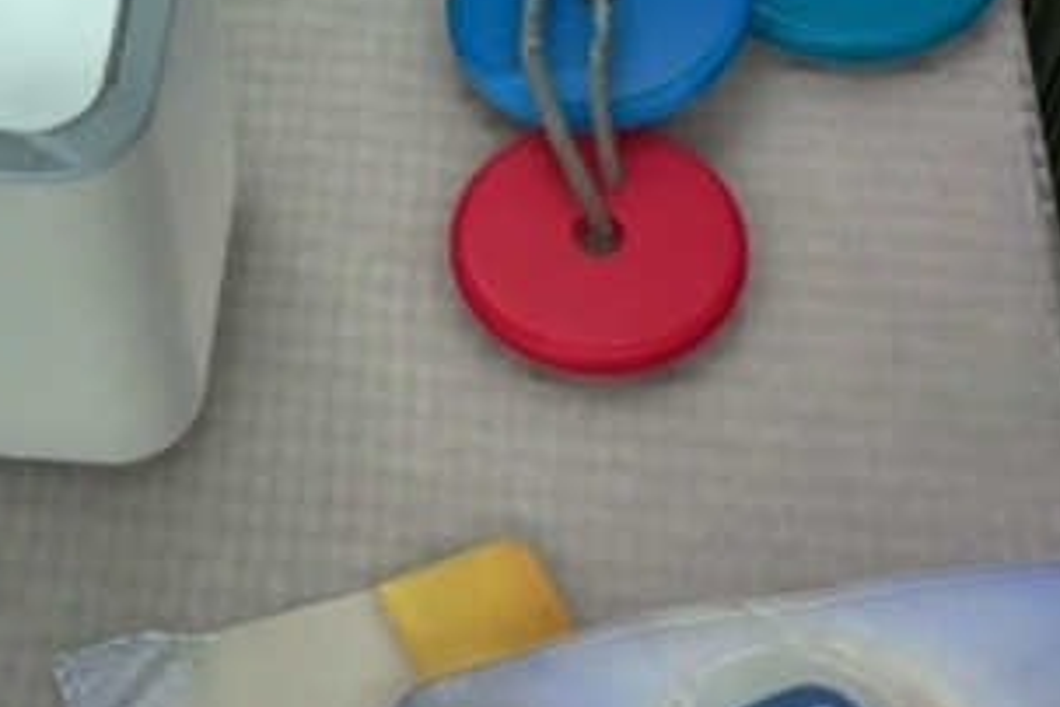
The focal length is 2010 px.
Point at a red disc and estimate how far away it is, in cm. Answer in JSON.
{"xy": [662, 197], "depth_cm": 65.3}
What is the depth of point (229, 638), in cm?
58.8
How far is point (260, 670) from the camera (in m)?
0.582
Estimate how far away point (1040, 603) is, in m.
0.507
